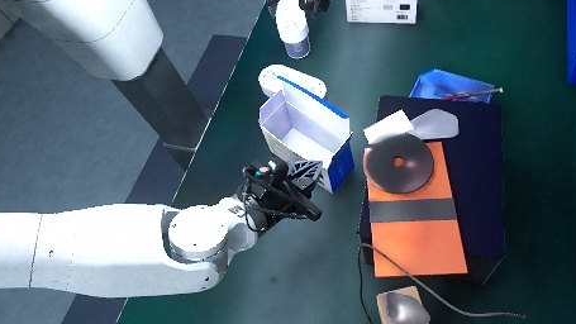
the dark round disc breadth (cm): 11.0
